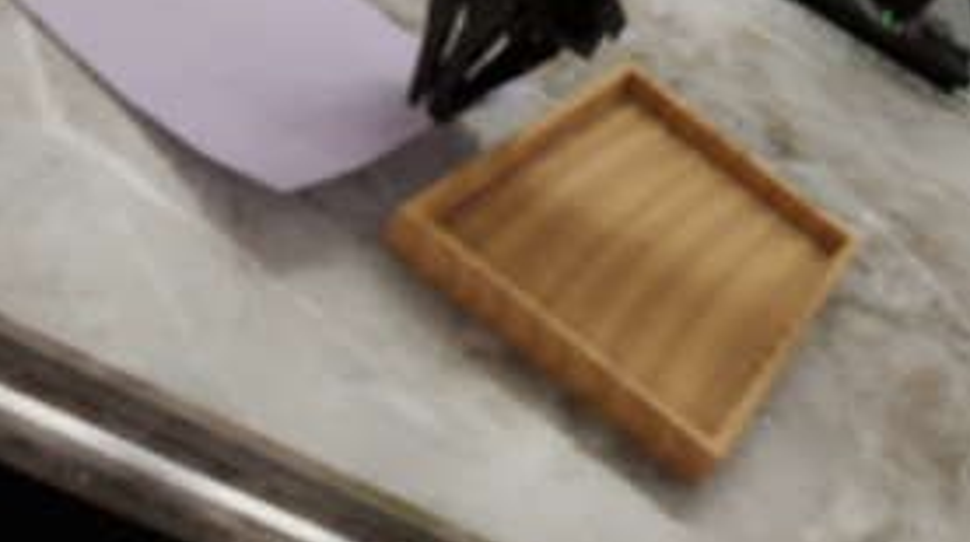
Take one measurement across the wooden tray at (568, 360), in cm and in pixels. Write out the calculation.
True size ~ 18.3 cm
Edge pixels: (403, 231), (710, 471)
Size in pixels = sqrt((710 - 403)**2 + (471 - 231)**2) = 390 px
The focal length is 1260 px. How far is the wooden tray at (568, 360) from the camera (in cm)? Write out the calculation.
Depth = focal length * true size / size in pixels = 1260 * 18.3 / 390 = 59.1 cm
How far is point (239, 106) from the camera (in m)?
0.603
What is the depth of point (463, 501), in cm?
51.9
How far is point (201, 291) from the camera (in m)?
0.522
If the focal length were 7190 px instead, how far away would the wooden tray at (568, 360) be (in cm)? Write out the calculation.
Depth = focal length * true size / size in pixels = 7190 * 18.3 / 390 = 337.4 cm
